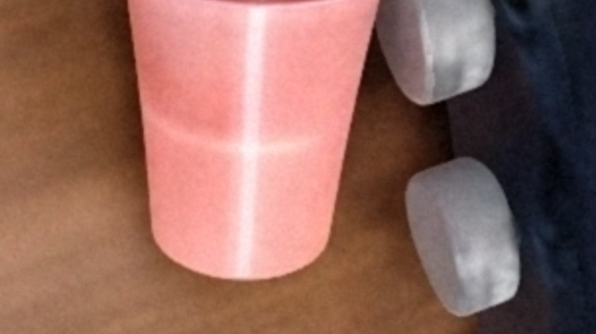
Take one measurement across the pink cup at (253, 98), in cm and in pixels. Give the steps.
True span ~ 3.5 cm
Opposite edges: (140, 98), (356, 98)
Span in the image = 356 - 140 = 216 px
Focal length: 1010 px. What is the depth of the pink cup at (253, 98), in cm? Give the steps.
Distance from the camera = focal length * true span / span in the image = 1010 * 3.5 / 216 = 16.4 cm
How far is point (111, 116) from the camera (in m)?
0.187
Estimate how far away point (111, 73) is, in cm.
18.3
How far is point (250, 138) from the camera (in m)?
0.155
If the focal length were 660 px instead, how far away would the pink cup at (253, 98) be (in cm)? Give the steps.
Distance from the camera = focal length * true span / span in the image = 660 * 3.5 / 216 = 10.7 cm
